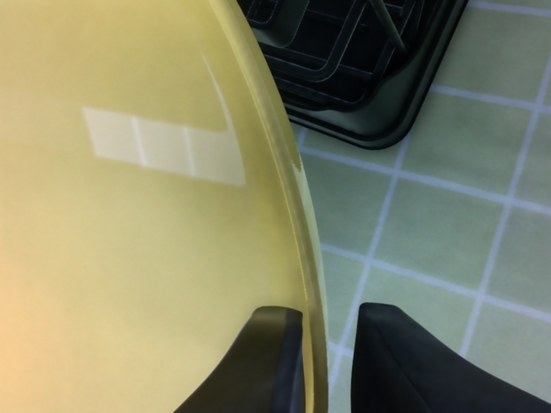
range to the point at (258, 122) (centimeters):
9
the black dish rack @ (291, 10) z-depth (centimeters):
17
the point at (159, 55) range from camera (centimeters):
9
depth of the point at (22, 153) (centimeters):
11
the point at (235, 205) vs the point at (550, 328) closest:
point at (235, 205)
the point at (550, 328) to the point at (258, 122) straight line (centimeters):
20
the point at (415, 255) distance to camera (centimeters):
26
